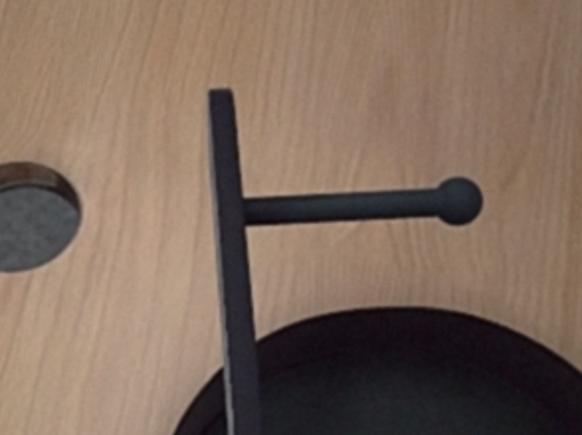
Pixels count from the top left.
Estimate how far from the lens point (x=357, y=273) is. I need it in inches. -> 15.7
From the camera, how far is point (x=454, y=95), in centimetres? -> 44.4
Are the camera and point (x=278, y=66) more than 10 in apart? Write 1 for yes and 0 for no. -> 1
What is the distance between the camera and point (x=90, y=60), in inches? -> 17.4
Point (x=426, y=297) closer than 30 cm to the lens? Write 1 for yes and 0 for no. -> 0
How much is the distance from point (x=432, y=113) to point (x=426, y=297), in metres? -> 0.082
